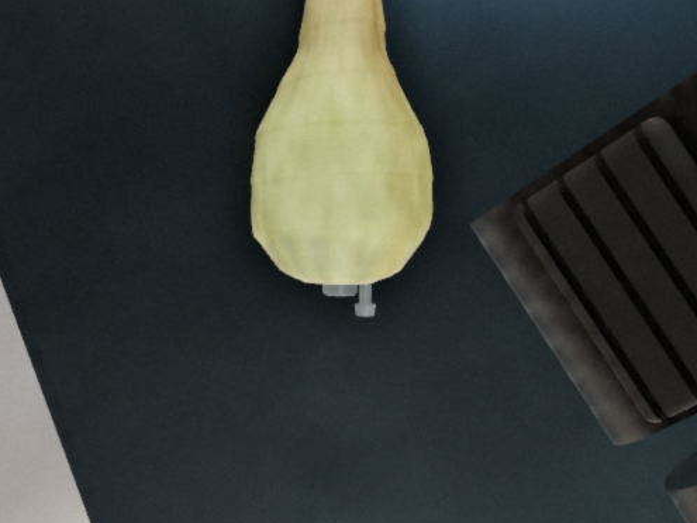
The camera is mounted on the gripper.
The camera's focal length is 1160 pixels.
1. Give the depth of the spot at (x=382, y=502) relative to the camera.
182 mm
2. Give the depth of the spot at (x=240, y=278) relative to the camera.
170 mm
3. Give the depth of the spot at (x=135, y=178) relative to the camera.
165 mm
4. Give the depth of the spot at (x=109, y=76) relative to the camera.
160 mm
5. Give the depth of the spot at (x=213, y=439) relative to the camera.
177 mm
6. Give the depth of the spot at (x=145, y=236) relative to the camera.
167 mm
